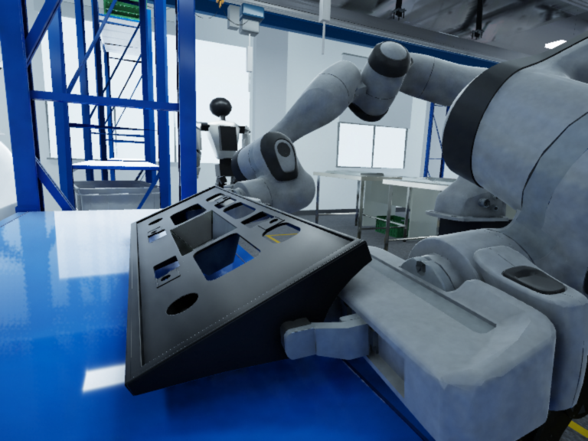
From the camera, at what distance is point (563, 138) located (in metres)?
0.212

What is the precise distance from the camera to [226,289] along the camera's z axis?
250 millimetres

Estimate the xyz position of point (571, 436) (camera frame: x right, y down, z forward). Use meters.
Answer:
(0.996, 0.776, 1.248)

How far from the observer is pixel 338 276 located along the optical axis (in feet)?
0.748

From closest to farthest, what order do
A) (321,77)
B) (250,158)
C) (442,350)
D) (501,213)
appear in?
(442,350) < (250,158) < (321,77) < (501,213)

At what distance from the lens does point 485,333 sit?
17.3 cm

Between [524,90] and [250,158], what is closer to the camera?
[524,90]

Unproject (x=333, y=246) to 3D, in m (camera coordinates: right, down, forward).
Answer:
(0.028, 0.018, 0.251)

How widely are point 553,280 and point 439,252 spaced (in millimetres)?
70

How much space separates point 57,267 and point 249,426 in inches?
14.66

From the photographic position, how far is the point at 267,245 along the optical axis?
0.298m

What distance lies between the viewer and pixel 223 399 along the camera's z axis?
8.26 inches

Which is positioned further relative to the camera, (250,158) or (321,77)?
(321,77)

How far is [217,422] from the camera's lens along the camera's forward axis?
19.1 centimetres

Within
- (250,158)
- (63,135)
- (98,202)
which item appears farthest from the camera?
(98,202)

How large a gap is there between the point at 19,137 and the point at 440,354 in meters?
0.976

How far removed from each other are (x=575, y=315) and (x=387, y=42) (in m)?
0.837

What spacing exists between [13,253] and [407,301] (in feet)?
1.781

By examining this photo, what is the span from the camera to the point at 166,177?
5.027 feet

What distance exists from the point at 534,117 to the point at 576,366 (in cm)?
15.3

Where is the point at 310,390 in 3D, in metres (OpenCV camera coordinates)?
(0.010, 0.108, 0.221)

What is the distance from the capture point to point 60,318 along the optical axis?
303 mm
